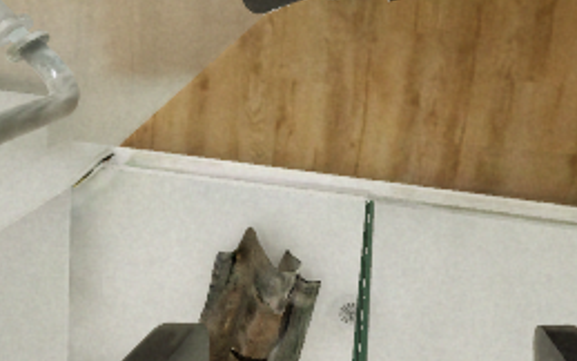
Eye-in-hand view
how far between point (177, 152) and the crumpled towel @ (263, 308)
[m]
Answer: 0.46
how far away is point (270, 295) from the camera in this shot
[m]
Answer: 1.41
Find the distance between point (139, 163) and the camera. [m]
Answer: 1.48
Distance of the crumpled towel @ (263, 308) from the lens (m)?
Answer: 1.43
What's the z-distance of point (201, 123) from the camera (m)?
Answer: 1.42
What's the range from the camera to point (317, 172) (m)?
Answer: 1.41
